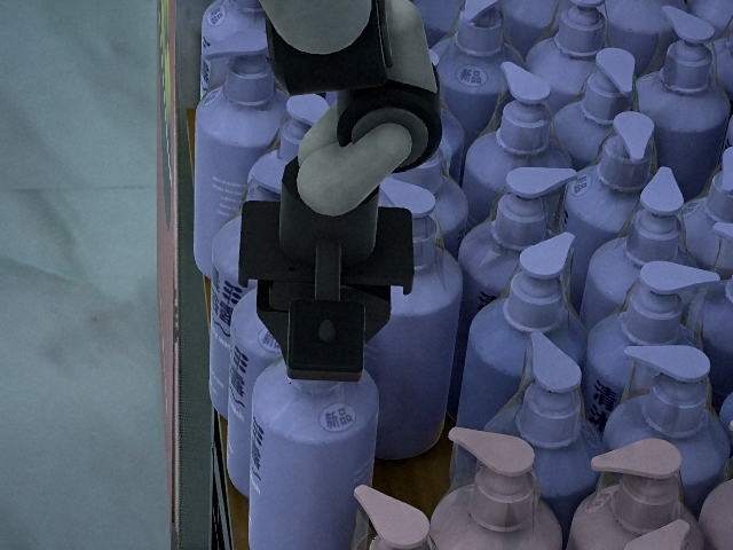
point x=147, y=435 depth - 7.4 ft.
point x=147, y=295 to point x=348, y=350 dist - 4.7 ft.
point x=545, y=355 to point x=147, y=435 dist - 3.8 ft.
larger camera distance point x=573, y=217 or point x=545, y=355 - Point x=573, y=217.
depth of point x=147, y=295 - 8.0 ft.
point x=419, y=409 camera range - 4.5 ft.
